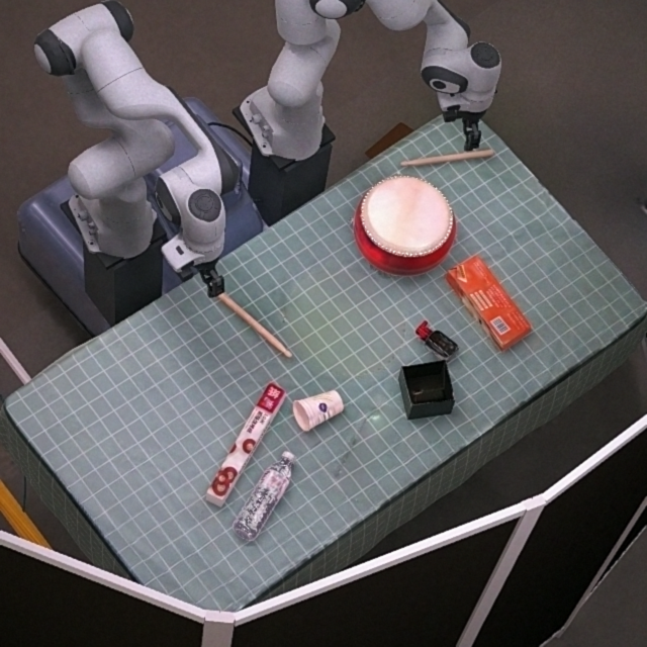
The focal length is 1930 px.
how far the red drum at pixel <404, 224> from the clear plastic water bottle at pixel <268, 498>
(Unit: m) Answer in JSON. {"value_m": 0.74}
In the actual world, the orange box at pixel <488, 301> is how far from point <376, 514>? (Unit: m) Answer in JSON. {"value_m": 0.59}
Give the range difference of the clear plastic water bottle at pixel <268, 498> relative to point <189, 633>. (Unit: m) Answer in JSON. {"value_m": 1.03}
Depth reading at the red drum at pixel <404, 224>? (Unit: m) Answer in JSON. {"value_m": 4.52}
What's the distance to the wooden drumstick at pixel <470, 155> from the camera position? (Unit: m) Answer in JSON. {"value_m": 4.76}
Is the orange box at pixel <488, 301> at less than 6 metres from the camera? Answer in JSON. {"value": true}
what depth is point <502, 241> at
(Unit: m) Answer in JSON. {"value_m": 4.68}
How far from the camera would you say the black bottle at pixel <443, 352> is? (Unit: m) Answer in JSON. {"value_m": 4.48}
